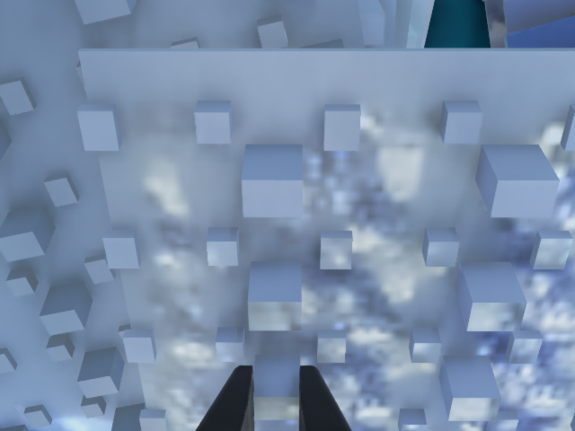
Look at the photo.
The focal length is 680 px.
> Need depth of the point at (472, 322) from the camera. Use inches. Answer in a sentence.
From the viewpoint of this photo, the point at (472, 322) is 5 in away.
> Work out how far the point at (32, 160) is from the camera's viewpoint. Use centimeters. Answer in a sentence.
In camera coordinates, the point at (32, 160) has a depth of 16 cm.
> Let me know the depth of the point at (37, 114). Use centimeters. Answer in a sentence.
From where the picture was taken, the point at (37, 114) is about 15 cm away.
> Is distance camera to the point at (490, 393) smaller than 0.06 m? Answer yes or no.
No.
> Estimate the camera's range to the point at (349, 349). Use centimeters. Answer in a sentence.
From the viewpoint of this photo, the point at (349, 349) is 14 cm away.
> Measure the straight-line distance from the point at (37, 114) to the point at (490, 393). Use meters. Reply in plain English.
Straight-line distance, the point at (37, 114) to the point at (490, 393): 0.11 m.
